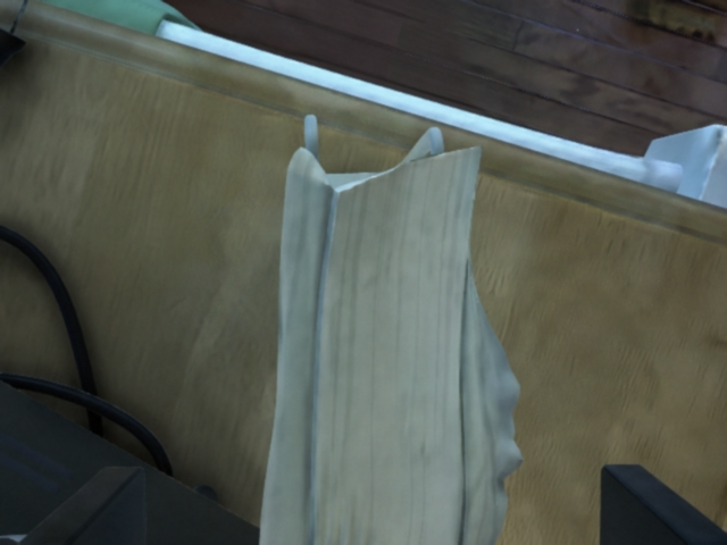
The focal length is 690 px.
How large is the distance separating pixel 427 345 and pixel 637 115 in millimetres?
1207

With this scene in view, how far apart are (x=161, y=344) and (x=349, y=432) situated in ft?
0.629

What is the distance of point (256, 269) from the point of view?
30.9cm

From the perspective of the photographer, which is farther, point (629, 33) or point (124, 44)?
point (629, 33)

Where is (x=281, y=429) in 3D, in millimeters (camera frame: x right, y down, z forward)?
(-16, 31, 137)

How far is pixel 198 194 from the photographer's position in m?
0.306

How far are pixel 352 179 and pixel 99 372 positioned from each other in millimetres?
143

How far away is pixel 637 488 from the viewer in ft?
0.380

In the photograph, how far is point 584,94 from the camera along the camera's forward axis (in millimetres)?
1210

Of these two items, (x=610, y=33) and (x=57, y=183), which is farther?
(x=610, y=33)

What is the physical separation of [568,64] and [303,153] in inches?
46.55

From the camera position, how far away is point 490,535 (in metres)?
0.149

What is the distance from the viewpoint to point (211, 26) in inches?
46.79

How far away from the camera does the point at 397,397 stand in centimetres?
14.1

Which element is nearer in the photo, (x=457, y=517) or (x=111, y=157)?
(x=457, y=517)

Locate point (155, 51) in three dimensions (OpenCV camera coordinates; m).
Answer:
(-0.092, -0.097, 0.304)

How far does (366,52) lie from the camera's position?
1.197 metres
